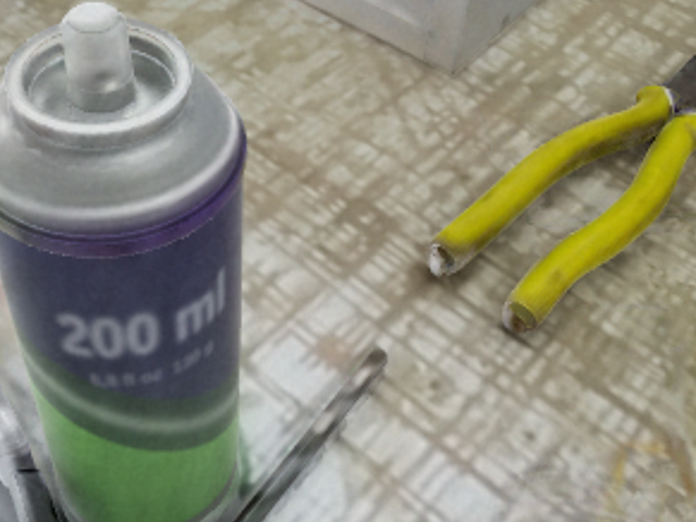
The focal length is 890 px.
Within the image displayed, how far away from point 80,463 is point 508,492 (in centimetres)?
12.4

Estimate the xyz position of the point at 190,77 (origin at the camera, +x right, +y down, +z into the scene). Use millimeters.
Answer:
(-27, -32, 151)

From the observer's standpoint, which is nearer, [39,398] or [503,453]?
[39,398]

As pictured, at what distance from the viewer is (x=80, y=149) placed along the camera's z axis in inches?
5.67

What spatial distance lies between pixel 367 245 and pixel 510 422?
81 millimetres

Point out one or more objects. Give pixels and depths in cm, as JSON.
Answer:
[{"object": "yellow handled pliers", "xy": [678, 101], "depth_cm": 37.4}]

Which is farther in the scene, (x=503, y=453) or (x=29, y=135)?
(x=503, y=453)

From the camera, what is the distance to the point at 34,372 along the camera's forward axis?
19.0 cm

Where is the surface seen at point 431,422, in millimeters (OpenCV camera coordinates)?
(25, 48, 279)

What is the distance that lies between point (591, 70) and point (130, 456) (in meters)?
0.287

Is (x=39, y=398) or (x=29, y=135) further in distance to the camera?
(x=39, y=398)

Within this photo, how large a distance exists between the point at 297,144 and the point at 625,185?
0.432ft

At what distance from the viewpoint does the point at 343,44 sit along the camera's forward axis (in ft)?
1.306

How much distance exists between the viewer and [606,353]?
0.302 metres

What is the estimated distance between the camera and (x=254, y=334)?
0.293m

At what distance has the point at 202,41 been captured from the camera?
1.278 ft

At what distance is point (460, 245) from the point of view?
30.7 cm

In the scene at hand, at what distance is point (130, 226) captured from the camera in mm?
149
